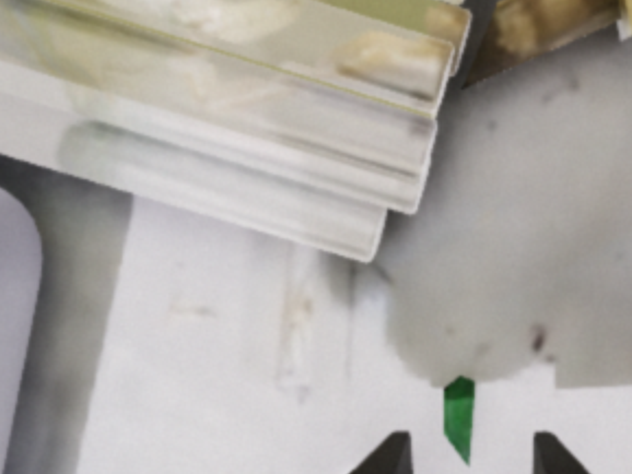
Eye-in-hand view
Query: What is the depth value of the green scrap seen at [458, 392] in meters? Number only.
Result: 0.127
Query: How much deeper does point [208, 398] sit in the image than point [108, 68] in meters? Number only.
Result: 0.031
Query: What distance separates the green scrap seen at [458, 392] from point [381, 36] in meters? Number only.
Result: 0.066
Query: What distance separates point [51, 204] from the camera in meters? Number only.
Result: 0.142
